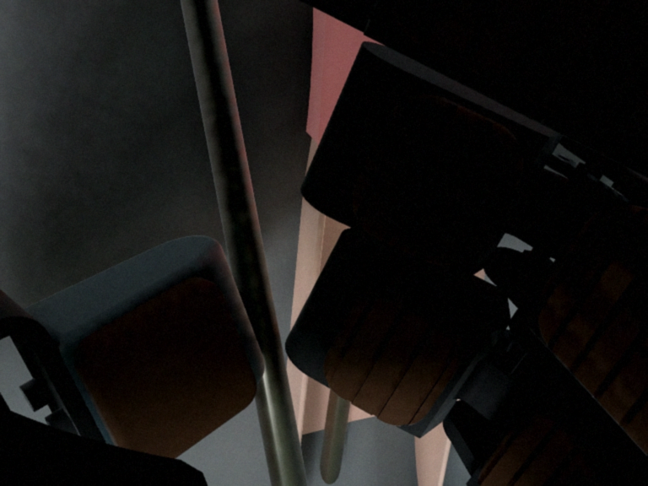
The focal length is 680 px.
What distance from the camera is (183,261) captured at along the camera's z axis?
0.084 m

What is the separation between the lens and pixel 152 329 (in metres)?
0.076

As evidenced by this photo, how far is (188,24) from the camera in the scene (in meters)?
0.089

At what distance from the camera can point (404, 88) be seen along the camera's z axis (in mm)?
74

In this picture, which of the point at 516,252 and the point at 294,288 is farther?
the point at 294,288

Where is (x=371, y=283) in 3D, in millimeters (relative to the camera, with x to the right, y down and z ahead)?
(6, 5, 88)

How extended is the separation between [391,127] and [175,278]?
3.1 cm

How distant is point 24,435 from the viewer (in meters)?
0.016

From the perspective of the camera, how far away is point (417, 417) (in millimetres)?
90

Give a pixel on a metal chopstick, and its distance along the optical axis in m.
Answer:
(241, 242), 0.095 m

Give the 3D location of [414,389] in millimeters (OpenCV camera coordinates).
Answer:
(12, 19, 88)

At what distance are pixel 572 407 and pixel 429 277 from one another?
0.025 m

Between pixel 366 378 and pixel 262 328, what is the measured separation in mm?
18

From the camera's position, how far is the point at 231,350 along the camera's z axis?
0.083 m

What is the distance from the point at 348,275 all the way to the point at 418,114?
25 mm

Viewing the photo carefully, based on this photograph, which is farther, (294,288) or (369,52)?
(294,288)

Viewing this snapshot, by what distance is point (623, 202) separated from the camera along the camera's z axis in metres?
0.075
